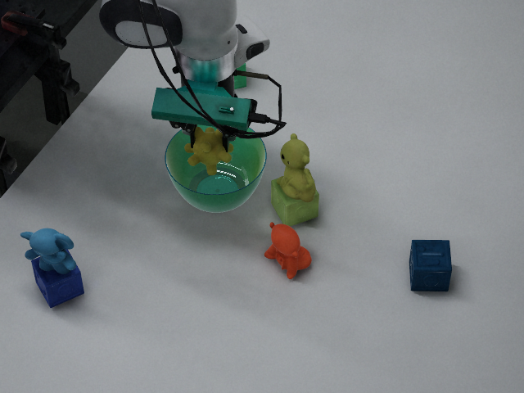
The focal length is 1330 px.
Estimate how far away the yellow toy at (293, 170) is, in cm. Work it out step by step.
Actual span ~ 8.8 cm
Opposite edges: (288, 140), (299, 199)
Apparent span = sqrt((299 - 288)**2 + (199 - 140)**2) = 60 px
Depth = focal length * actual span / apparent span = 1330 * 8.8 / 60 = 195.1 cm
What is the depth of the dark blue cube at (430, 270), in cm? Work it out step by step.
Actual span ~ 7.4 cm
Opposite edges: (430, 240), (430, 291)
Apparent span = 291 - 240 = 51 px
Depth = focal length * actual span / apparent span = 1330 * 7.4 / 51 = 193.0 cm
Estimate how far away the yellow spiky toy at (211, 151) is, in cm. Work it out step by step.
Actual span ~ 5.8 cm
Opposite edges: (195, 141), (228, 162)
Apparent span = sqrt((228 - 195)**2 + (162 - 141)**2) = 39 px
Depth = focal length * actual span / apparent span = 1330 * 5.8 / 39 = 197.8 cm
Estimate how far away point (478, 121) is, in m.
2.125
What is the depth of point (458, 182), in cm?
204.6
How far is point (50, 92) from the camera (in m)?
2.165
